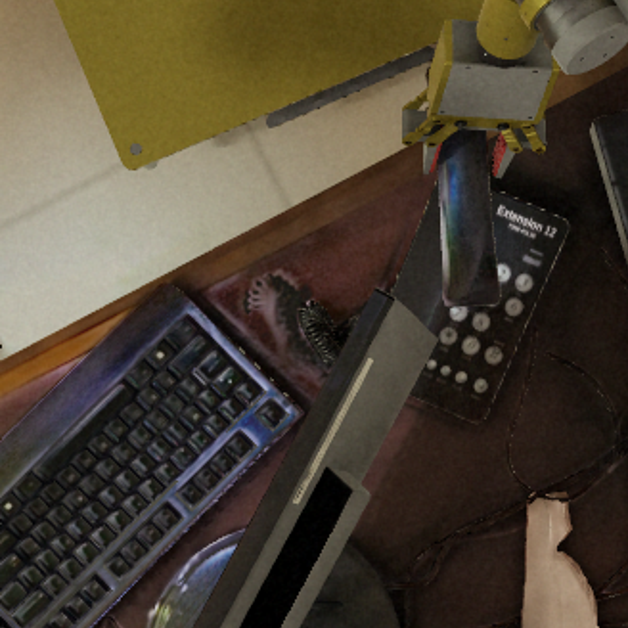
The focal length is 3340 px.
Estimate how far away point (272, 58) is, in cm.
345.9
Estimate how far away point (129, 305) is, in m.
2.970
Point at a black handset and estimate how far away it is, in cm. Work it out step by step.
Location: (462, 150)
Opposite edges: (440, 219), (491, 216)
Apparent size = √((491 − 440)² + (219 − 216)²) = 51 px
Physical size ≈ 4.3 cm
Distance = focal length × physical size ÷ apparent size = 3340 × 4.3 ÷ 51 = 281.6 cm
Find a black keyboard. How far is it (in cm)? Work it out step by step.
Location: (144, 424)
Opposite edges: (36, 405), (174, 543)
Apparent size = √((174 − 36)² + (543 − 405)²) = 195 px
Physical size ≈ 17.5 cm
Distance = focal length × physical size ÷ apparent size = 3340 × 17.5 ÷ 195 = 299.7 cm
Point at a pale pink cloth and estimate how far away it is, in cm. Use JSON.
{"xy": [550, 575], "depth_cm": 291.9}
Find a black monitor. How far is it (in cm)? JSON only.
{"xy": [389, 362], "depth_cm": 265.6}
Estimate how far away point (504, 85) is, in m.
2.642
